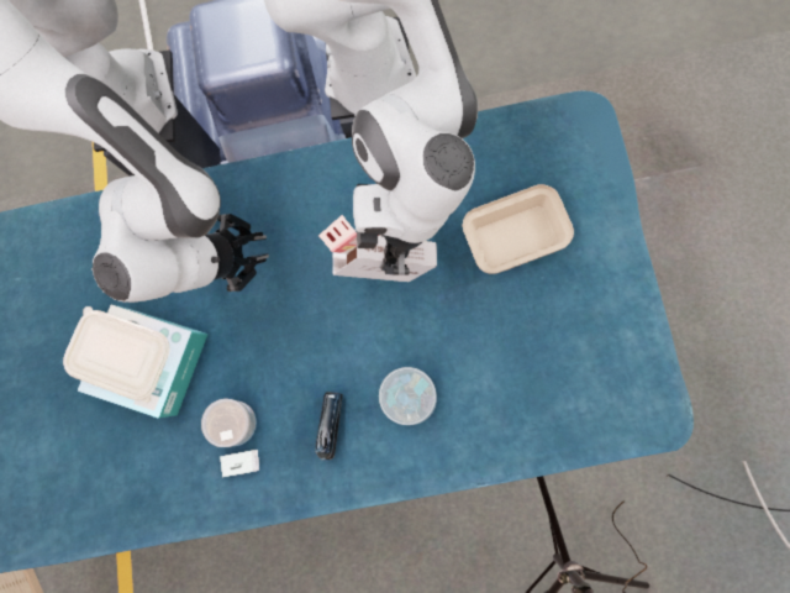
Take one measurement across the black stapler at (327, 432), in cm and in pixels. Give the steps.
True span ≈ 12.0 cm
Edges: (324, 459), (332, 391)
Apparent span = √((332 − 324)² + (459 − 391)²) = 68 px
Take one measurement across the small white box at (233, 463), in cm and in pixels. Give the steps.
True span ≈ 6.8 cm
Edges: (221, 466), (257, 460)
Apparent span = √((257 − 221)² + (466 − 460)²) = 36 px
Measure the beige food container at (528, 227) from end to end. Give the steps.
True span ≈ 18.7 cm
Edges: (469, 247), (565, 211)
Apparent span = √((565 − 469)² + (247 − 211)²) = 103 px
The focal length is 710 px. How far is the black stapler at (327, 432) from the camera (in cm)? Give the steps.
Depth = focal length × true span / apparent span = 710 × 12.0 / 68 = 125.3 cm
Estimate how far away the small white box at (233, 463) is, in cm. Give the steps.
Depth = focal length × true span / apparent span = 710 × 6.8 / 36 = 134.1 cm
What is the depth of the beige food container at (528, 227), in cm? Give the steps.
Depth = focal length × true span / apparent span = 710 × 18.7 / 103 = 128.9 cm
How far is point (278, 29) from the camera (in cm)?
145.2
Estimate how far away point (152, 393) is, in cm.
126.7
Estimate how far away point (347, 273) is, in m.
1.204
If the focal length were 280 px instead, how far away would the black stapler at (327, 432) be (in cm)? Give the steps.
Depth = focal length × true span / apparent span = 280 × 12.0 / 68 = 49.4 cm
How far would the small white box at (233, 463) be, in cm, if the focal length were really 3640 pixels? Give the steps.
Depth = focal length × true span / apparent span = 3640 × 6.8 / 36 = 687.6 cm
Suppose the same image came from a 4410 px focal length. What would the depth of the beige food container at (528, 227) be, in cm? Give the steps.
Depth = focal length × true span / apparent span = 4410 × 18.7 / 103 = 800.7 cm
